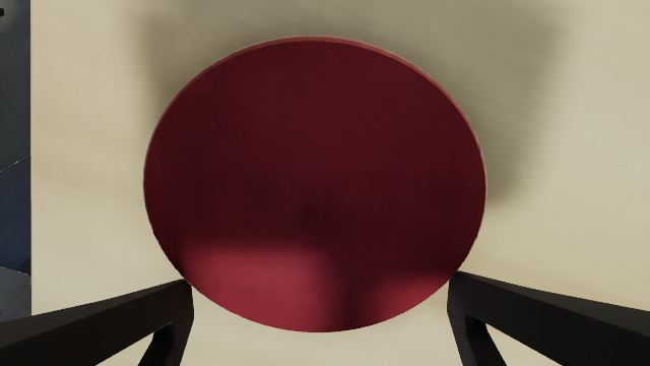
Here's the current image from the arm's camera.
Q1. I'd like to know the width of the red round coaster. Write numbers in words.
A1. Eighty-eight millimetres

Q2. What's the depth to the red round coaster? Write numbers in words.
A2. Ninety-six millimetres

